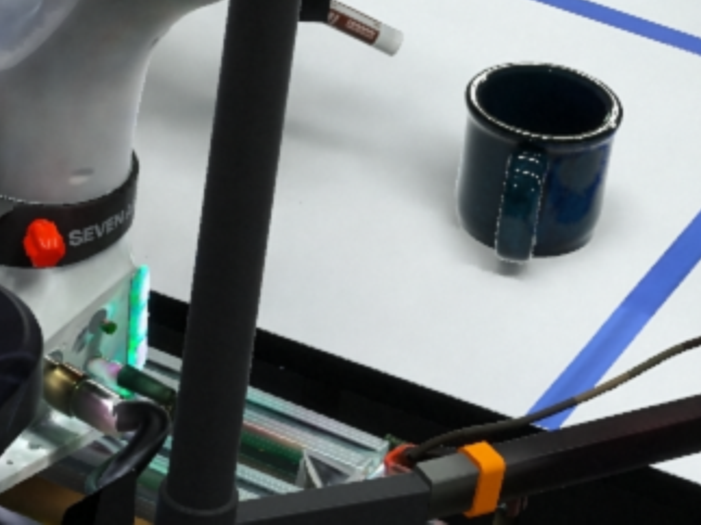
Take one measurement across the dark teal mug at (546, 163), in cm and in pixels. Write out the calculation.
Actual size: about 9.7 cm
Edges: (460, 155), (607, 169)
Apparent size = sqrt((607 - 460)^2 + (169 - 155)^2) = 148 px
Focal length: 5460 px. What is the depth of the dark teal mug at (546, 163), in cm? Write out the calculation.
Depth = focal length * actual size / apparent size = 5460 * 9.7 / 148 = 357.9 cm
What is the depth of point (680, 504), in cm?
340.0
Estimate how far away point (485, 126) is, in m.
3.557
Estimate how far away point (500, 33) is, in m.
3.847
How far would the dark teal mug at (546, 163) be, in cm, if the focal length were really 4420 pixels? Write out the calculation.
Depth = focal length * actual size / apparent size = 4420 * 9.7 / 148 = 289.7 cm
